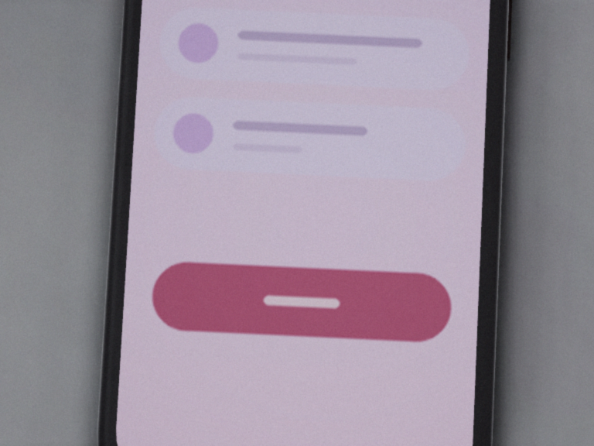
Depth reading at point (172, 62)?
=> About 605 mm.
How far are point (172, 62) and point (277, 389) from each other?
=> About 66 mm.
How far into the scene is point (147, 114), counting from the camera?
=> About 603 mm.
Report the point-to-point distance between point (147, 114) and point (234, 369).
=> About 52 mm.
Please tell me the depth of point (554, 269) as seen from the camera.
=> About 608 mm.
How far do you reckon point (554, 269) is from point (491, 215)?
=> About 19 mm.
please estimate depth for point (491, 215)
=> About 599 mm.
